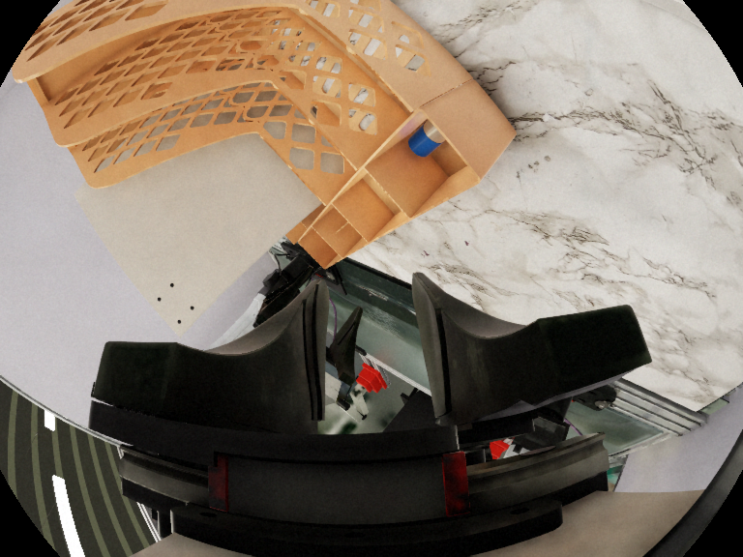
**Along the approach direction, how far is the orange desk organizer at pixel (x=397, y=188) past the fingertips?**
approximately 11.0 cm

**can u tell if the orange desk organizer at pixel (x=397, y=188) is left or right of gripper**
right

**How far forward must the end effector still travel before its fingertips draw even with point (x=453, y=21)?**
approximately 17.3 cm

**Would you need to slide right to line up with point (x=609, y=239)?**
yes

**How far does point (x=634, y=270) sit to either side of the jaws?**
right by 26.0 cm

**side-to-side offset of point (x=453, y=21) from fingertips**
right by 7.6 cm

